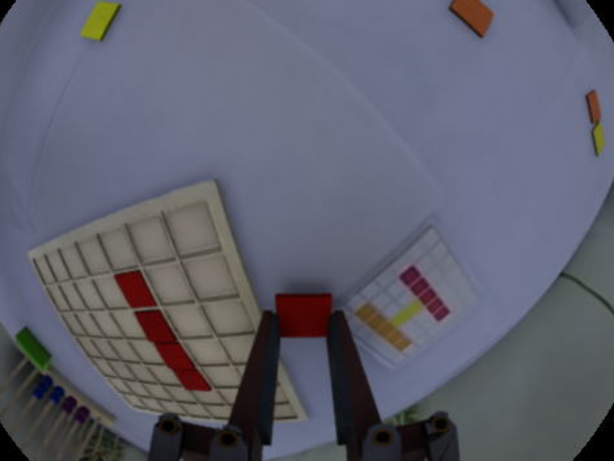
The segment joining the beige grid board located at (178, 256) and the pattern card located at (416, 286) has a length of 14 cm.
The estimated depth of the pattern card located at (416, 286) from the camera is 14 cm.
The camera sees the beige grid board located at (178, 256) at a depth of 12 cm.
